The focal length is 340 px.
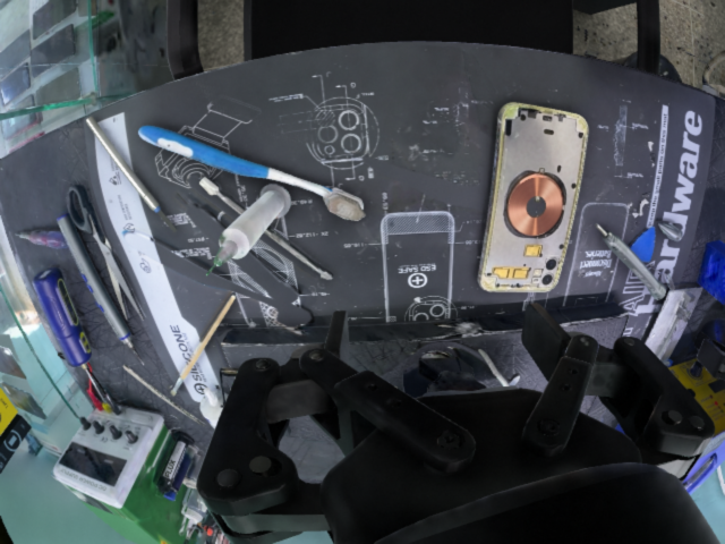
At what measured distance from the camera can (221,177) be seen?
242mm

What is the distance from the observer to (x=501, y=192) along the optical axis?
0.231m

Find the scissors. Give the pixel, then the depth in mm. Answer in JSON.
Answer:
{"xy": [110, 257], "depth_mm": 272}

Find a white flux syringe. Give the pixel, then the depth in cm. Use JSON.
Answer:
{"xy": [254, 227], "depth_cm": 18.5}

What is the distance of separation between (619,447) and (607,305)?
28.0 centimetres

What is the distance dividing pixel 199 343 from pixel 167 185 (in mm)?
158

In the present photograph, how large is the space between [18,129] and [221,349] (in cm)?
83.5

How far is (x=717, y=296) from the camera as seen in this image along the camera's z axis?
9.05 inches

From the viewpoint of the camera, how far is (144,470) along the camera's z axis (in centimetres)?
32.7

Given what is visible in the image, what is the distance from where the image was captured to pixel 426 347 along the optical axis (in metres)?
0.277

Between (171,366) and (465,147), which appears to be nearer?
(465,147)

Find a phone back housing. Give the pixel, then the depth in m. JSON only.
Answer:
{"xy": [531, 243], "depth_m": 0.248}

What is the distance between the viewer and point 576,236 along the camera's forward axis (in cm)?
25.2

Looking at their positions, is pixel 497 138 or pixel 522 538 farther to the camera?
pixel 497 138

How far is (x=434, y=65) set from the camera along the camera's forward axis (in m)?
0.200

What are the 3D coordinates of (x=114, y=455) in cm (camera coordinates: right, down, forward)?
(-31.7, 23.4, 31.4)

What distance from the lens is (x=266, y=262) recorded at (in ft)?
0.901

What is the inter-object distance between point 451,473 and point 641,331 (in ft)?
1.253

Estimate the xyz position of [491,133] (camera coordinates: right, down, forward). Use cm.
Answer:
(9.2, -9.9, 21.9)

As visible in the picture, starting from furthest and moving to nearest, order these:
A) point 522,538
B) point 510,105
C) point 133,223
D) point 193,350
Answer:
point 193,350 > point 133,223 > point 510,105 > point 522,538
